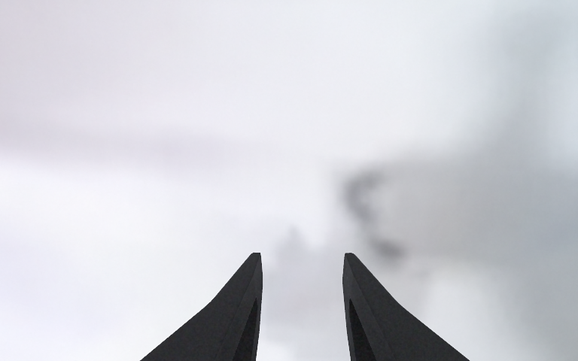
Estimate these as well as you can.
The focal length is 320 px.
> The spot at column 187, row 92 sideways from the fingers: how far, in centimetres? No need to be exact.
6 cm to the left
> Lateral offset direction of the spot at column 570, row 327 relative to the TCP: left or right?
right
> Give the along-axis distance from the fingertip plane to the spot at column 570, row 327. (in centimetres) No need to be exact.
approx. 6 cm
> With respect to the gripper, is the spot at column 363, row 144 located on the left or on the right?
right
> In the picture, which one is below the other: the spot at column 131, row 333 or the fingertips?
the spot at column 131, row 333
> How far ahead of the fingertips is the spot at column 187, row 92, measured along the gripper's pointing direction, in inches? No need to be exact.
approx. 3 in
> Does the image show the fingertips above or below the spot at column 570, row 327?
above
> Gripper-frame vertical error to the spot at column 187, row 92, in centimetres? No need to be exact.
4 cm up
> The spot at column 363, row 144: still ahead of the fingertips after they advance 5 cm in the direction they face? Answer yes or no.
yes
